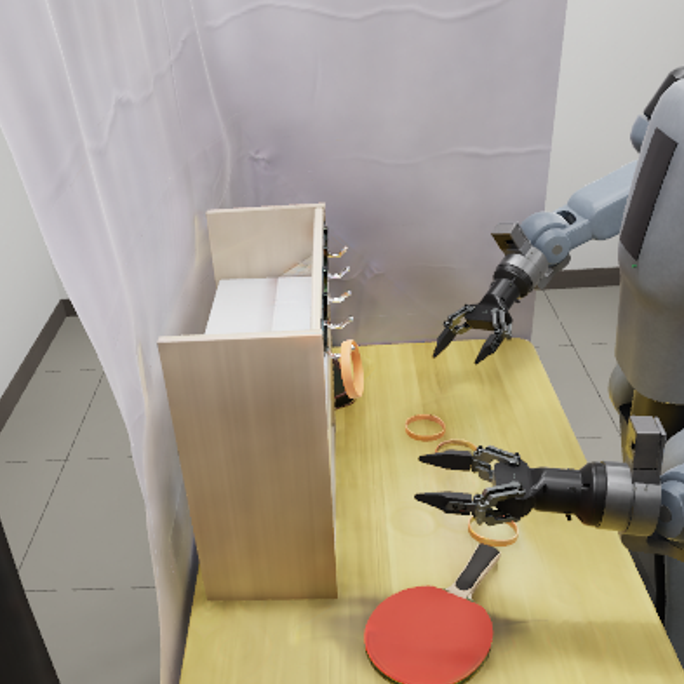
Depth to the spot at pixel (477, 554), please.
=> It's 1089mm away.
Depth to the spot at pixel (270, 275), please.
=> It's 1253mm away.
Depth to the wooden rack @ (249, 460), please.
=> It's 938mm away.
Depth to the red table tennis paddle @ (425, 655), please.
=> It's 950mm away.
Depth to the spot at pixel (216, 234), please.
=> It's 1220mm away.
